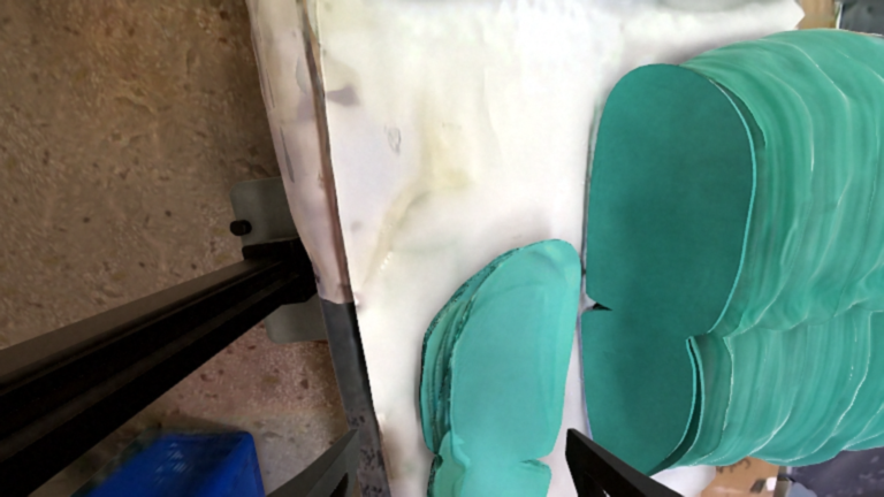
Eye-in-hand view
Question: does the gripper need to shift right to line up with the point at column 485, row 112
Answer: Yes.

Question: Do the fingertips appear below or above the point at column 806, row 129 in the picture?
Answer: Below.

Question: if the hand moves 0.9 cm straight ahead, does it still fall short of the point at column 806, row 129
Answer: Yes.

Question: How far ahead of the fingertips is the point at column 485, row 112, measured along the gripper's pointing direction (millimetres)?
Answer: 66 mm.

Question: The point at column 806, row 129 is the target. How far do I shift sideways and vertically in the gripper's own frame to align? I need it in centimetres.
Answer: Right: 14.3 cm / up: 12.9 cm.

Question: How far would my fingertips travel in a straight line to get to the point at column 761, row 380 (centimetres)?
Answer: 16.3 cm.

